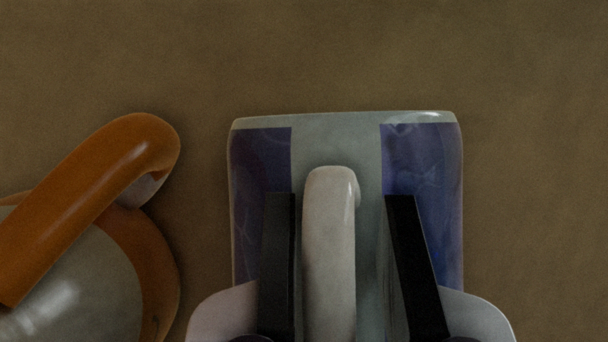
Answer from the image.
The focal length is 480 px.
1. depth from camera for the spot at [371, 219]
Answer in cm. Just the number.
12.5
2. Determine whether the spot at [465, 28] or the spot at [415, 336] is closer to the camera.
spot at [415, 336]
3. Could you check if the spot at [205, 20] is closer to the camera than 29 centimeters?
yes
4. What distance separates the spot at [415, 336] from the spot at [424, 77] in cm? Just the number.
13.6
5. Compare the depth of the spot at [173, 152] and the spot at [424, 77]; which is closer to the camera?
spot at [173, 152]
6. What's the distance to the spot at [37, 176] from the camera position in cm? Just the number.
19.9
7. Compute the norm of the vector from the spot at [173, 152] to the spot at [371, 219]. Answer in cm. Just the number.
7.8
